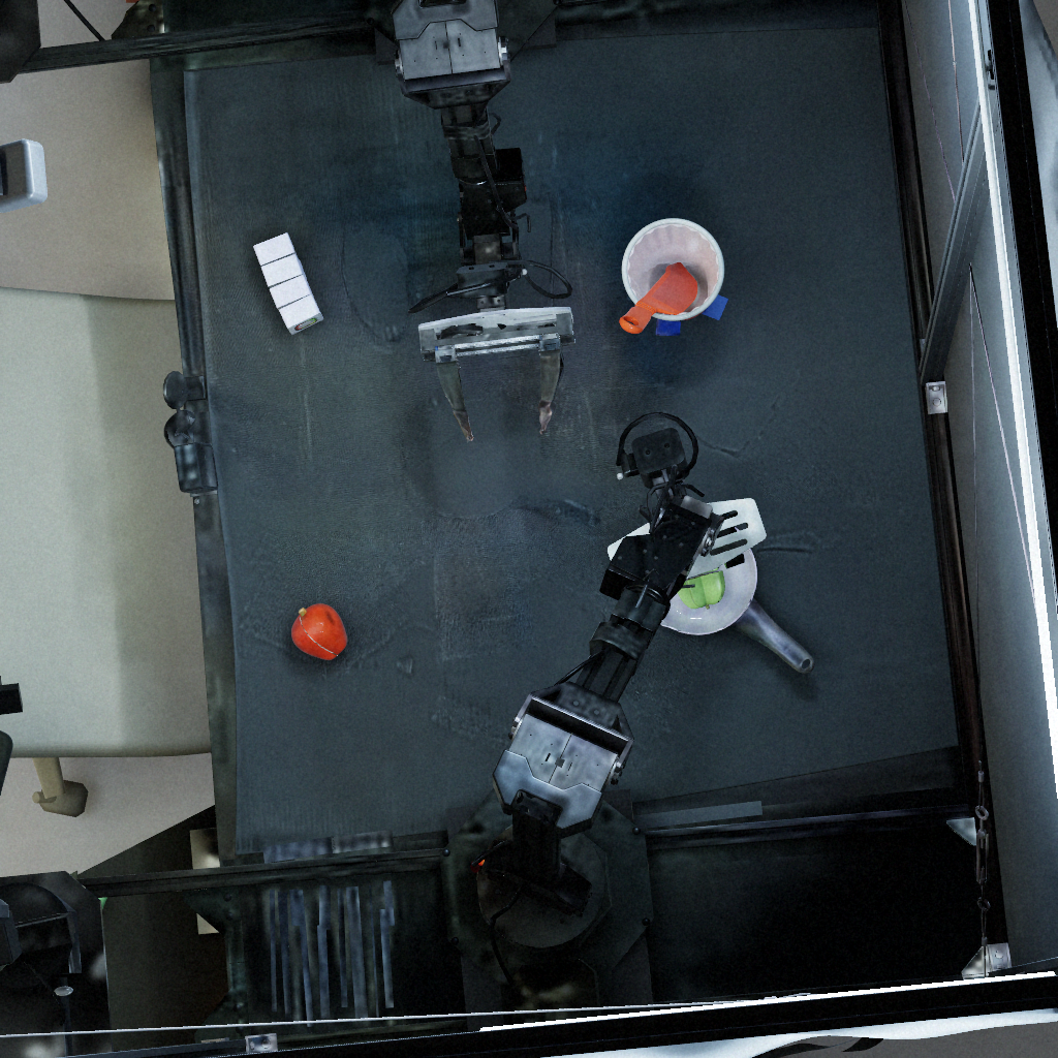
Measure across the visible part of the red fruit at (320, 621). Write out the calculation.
True size ≈ 5.4 cm
Endpoints: (306, 608), (345, 646)
Size in pixels = √((345 - 306)² + (646 - 608)²) = 54 px
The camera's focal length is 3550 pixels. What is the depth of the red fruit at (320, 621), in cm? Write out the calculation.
Depth = focal length × true size / size in pixels = 3550 × 5.4 / 54 = 355.0 cm
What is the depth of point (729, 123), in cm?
361.3
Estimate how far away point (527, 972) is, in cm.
344.0
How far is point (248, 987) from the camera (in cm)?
354.1
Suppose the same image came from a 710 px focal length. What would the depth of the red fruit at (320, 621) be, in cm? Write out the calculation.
Depth = focal length × true size / size in pixels = 710 × 5.4 / 54 = 71.0 cm
